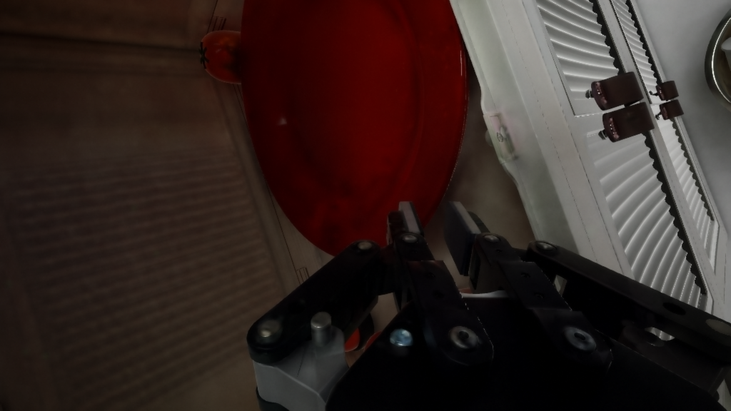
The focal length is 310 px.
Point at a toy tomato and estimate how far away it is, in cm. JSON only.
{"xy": [221, 56], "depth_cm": 30.9}
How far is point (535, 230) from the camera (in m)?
0.14
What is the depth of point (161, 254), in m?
0.29
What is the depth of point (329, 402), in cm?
6.5
